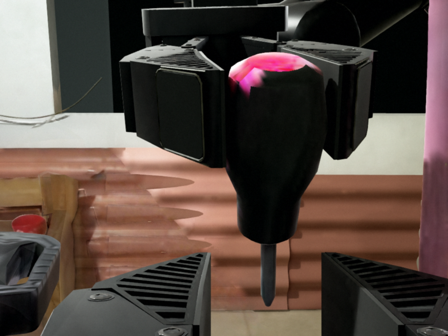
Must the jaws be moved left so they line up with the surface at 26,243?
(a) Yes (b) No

(a) Yes

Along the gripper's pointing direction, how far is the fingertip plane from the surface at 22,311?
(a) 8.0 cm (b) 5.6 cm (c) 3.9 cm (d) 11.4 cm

(a) 8.0 cm

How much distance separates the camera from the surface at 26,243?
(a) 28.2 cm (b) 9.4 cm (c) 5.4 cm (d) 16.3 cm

(a) 28.2 cm

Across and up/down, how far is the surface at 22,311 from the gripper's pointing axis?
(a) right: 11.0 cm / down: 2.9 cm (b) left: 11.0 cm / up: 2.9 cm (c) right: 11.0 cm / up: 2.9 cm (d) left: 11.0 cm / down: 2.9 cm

(d) left: 11.0 cm / down: 2.9 cm

